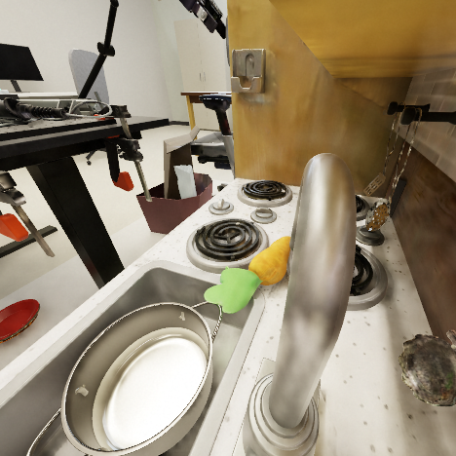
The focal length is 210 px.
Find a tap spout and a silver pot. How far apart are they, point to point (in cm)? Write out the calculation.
Tap spout: pixel (301, 336), depth ~ 6.3 cm
Silver pot: pixel (108, 403), depth ~ 22.0 cm
Difference across the image ~ 23.1 cm
Depth difference = 22.0 - 6.3 = 15.7 cm
Total distance = sqrt(difference across the image**2 + depth difference**2) = sqrt(23.1**2 + 15.7**2) = 27.9 cm
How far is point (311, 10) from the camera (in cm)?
6.5
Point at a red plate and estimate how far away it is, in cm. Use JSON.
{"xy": [2, 319], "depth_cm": 81.4}
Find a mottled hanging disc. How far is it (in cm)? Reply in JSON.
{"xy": [444, 381], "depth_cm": 12.1}
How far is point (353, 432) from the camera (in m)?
0.157
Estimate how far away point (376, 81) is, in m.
0.393
